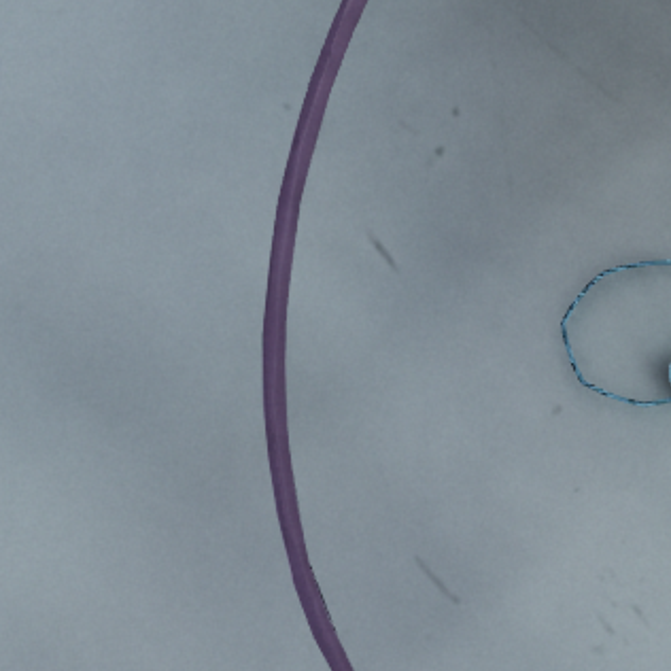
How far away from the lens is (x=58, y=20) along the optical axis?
0.583 m

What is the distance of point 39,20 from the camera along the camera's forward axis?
23.03 inches

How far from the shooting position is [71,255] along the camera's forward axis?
55.1 centimetres

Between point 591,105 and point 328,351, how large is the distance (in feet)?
0.499

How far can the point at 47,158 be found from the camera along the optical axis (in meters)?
0.566

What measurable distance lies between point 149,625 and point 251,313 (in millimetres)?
138

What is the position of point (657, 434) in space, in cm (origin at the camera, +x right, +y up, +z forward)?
(12.9, -3.9, 47.8)

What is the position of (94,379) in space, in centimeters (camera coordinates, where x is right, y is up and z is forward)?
(-10.3, -2.0, 53.3)

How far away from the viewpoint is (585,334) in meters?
0.495

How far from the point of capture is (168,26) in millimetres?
571

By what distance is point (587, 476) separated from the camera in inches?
18.87

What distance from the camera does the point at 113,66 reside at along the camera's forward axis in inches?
22.49

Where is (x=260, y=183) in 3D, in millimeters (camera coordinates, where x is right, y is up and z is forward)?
(-32, 64, 542)

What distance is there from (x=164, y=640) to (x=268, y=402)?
0.264 metres

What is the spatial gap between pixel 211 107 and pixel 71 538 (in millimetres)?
197

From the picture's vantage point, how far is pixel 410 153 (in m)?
0.532
